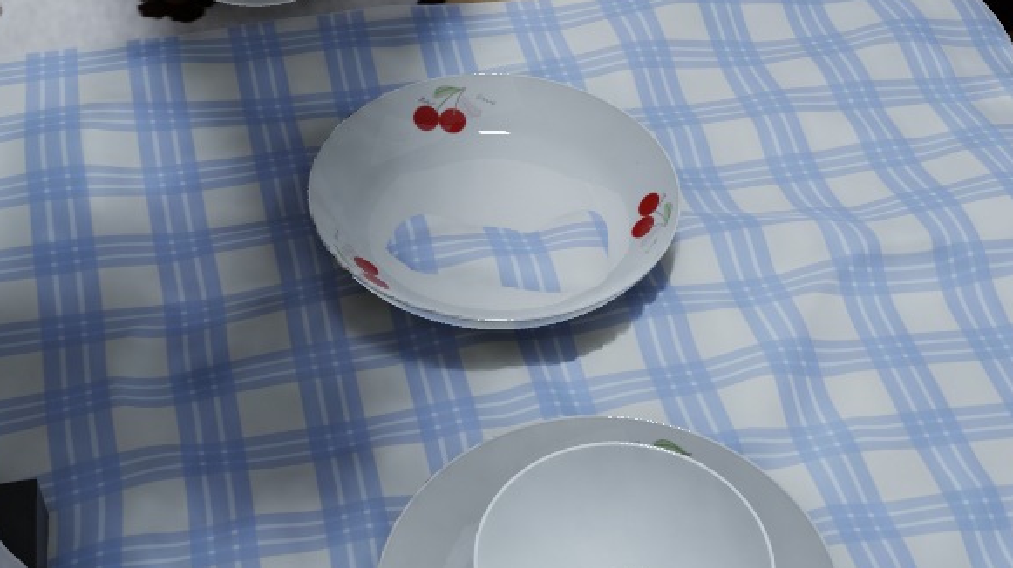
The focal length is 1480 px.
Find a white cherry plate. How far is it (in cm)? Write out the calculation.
Location: (403, 138)
Edges: (308, 201), (681, 201)
Size in the image = 681 - 308 = 373 px
Actual size ≈ 19.0 cm
Distance = focal length * actual size / size in the image = 1480 * 19.0 / 373 = 75.4 cm
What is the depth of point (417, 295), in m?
0.73
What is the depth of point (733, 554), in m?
0.60
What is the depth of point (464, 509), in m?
0.63
